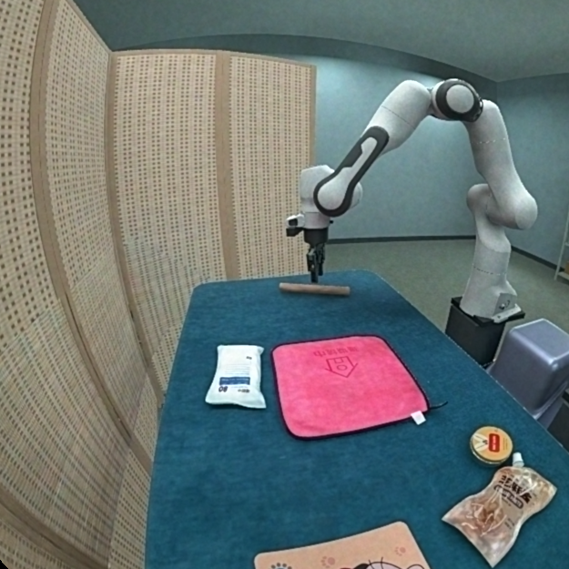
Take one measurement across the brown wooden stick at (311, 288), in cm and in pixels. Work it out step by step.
Physical size ~ 23.3 cm
Opposite edges: (279, 286), (349, 291)
Apparent size = sqrt((349 - 279)**2 + (291 - 286)**2) = 70 px
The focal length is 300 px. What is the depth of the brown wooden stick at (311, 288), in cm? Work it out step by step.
Distance from the camera = focal length * physical size / apparent size = 300 * 23.3 / 70 = 99.9 cm
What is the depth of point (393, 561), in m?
0.242
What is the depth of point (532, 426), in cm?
42.6
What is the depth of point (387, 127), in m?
0.644
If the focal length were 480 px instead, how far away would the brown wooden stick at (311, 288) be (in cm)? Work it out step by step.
Distance from the camera = focal length * physical size / apparent size = 480 * 23.3 / 70 = 159.8 cm
